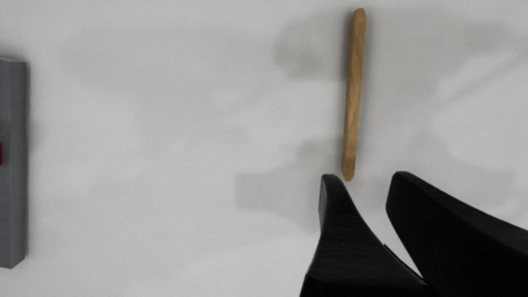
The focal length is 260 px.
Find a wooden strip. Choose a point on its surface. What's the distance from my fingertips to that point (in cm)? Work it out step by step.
Where the fingertips would meet: pixel (362, 191), depth ≈ 11.7 cm
Wooden strip: pixel (353, 122), depth ≈ 12.8 cm
Forward = object depth - fingertip depth = 12.8 - 11.7 = 1.1 cm
Right of the fingertips ≈ -0.1 cm
Down from the fingertips ≈ -3.2 cm
Total distance = √(forward² + right² + down²) = √(1.1² + (-0.1)² + (-3.2)²) = 3.4 cm
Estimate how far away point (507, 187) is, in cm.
14.6
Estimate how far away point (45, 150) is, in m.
0.14
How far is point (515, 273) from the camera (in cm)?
6.0
